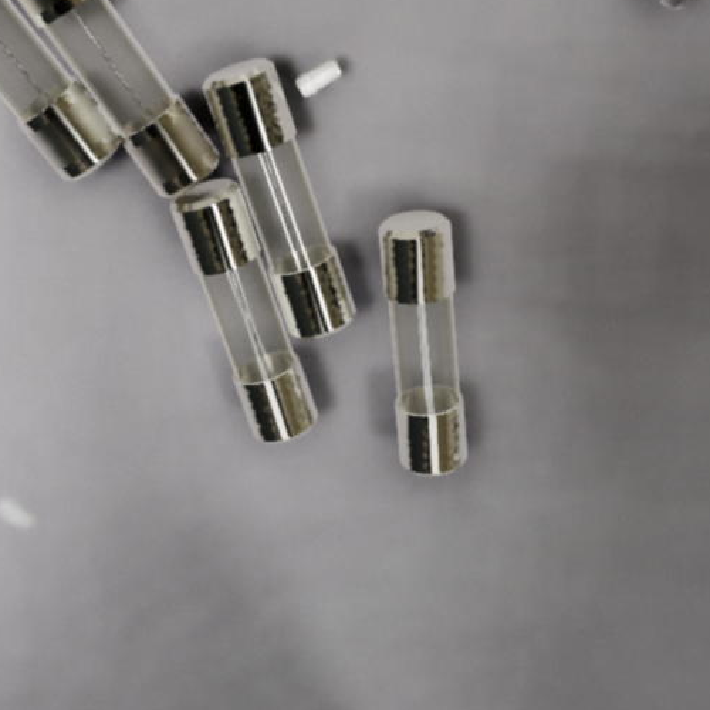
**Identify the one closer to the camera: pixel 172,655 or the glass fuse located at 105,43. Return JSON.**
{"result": "glass fuse located at 105,43"}

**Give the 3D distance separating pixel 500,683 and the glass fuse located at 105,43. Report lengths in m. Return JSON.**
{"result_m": 0.063}

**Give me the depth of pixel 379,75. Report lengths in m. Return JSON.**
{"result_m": 0.104}

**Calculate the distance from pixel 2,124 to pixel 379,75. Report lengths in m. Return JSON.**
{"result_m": 0.027}

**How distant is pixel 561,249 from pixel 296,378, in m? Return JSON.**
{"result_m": 0.022}

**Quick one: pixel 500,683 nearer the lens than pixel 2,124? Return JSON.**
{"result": false}

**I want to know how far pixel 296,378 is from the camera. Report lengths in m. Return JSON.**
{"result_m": 0.108}

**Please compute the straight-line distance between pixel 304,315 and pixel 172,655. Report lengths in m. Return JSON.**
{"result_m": 0.037}

